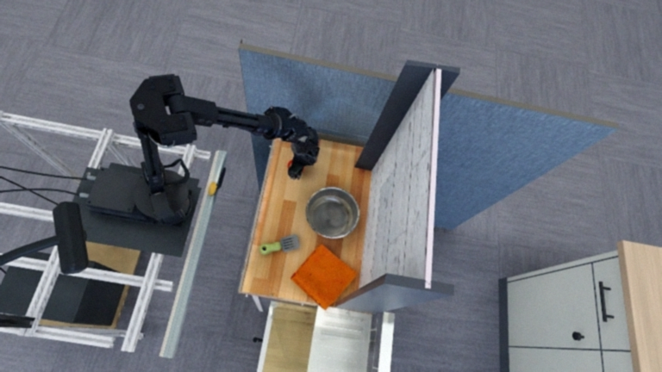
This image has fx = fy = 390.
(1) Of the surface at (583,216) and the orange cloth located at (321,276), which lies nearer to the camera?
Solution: orange cloth located at (321,276)
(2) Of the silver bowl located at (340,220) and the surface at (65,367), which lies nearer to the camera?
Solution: silver bowl located at (340,220)
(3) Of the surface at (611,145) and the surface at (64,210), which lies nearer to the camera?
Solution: surface at (64,210)
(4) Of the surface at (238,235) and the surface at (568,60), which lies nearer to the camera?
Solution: surface at (238,235)
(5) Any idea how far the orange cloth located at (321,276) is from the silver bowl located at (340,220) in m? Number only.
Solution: 0.14
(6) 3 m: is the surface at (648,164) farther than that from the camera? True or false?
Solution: false
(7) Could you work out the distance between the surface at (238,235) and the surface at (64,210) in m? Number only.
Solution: 1.00
